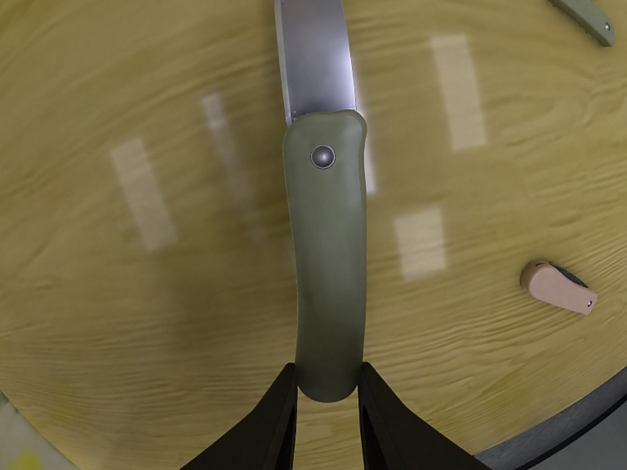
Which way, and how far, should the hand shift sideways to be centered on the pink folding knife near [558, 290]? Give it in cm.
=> right 15.8
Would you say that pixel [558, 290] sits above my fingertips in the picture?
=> Yes.
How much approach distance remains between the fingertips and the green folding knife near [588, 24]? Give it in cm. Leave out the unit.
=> 5.8
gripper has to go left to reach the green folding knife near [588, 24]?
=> No.
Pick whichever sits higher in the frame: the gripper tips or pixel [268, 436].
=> The gripper tips.
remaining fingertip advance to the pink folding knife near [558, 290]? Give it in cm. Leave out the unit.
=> 5.9
